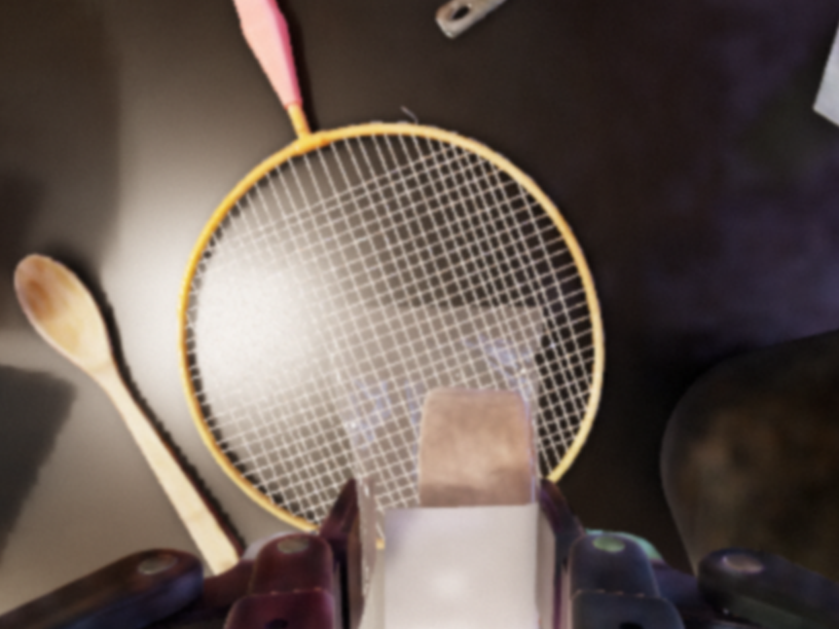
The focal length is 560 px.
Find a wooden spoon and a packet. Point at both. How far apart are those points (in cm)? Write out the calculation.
Wooden spoon: pixel (66, 319), depth ≈ 39.7 cm
Packet: pixel (463, 564), depth ≈ 11.2 cm
Difference across the image ≈ 28.4 cm
Depth difference = 39.7 - 11.2 = 28.5 cm
Straight-line distance = sqrt(difference across the image^2 + depth difference^2) = sqrt(28.4^2 + 28.5^2) = 40.2 cm
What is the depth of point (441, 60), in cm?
37.4
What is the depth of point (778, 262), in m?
0.379
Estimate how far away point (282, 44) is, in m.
0.358
